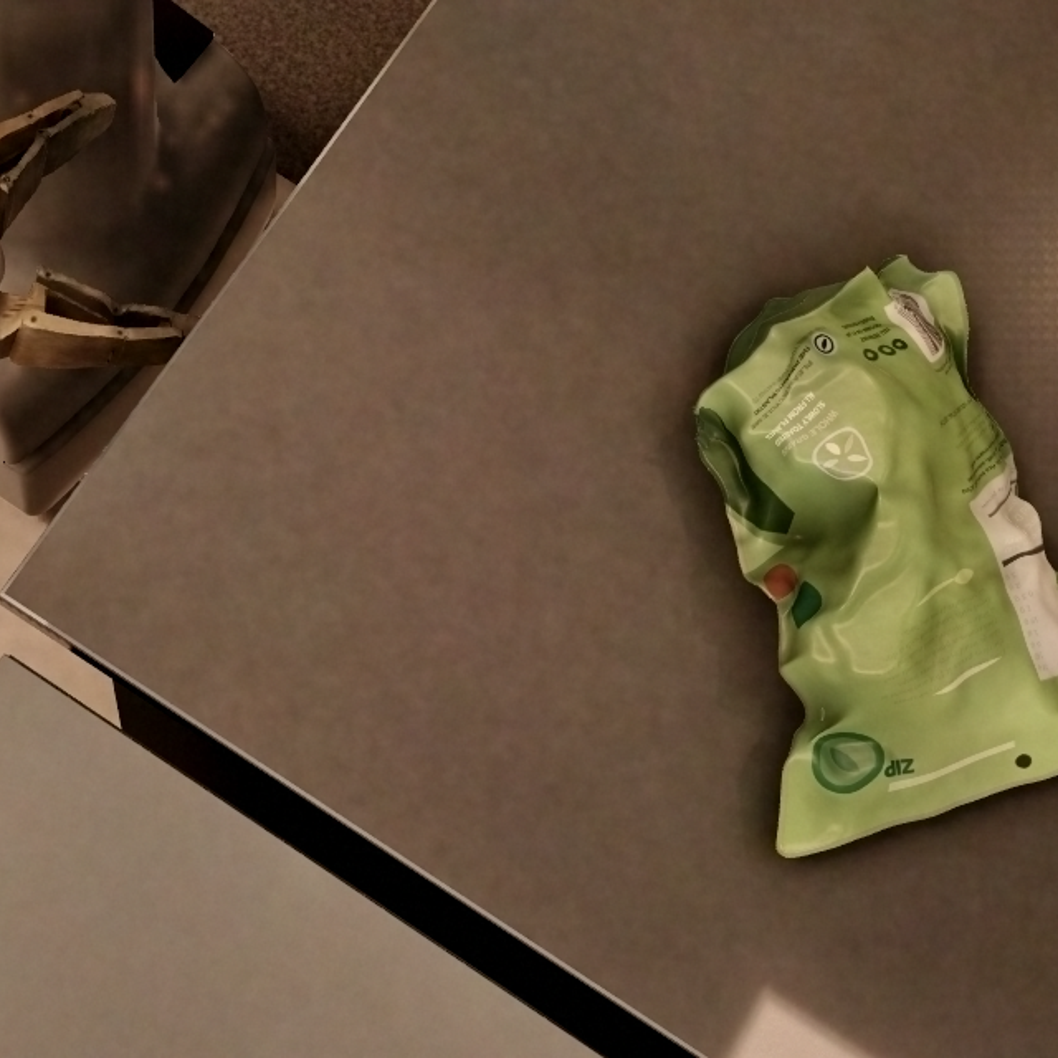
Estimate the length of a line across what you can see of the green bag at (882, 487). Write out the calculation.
Real size ~ 19.5 cm
Opposite edges: (813, 289), (990, 794)
Apparent size = sqrt((990 - 813)**2 + (794 - 289)**2) = 535 px
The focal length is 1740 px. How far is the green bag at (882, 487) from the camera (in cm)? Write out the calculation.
Depth = focal length * real size / apparent size = 1740 * 19.5 / 535 = 63.4 cm
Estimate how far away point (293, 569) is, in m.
0.65
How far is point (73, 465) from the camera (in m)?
1.46
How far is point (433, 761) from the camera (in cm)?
63.6
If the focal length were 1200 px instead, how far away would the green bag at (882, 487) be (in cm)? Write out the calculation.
Depth = focal length * real size / apparent size = 1200 * 19.5 / 535 = 43.7 cm
